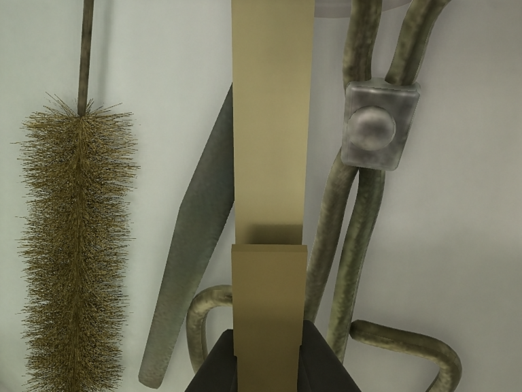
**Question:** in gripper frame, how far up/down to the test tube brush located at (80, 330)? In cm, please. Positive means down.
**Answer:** 1.8

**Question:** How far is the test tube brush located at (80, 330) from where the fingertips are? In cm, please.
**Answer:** 5.7

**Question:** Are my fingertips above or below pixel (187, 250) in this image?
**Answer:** below

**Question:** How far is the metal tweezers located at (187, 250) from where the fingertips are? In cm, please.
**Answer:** 2.9

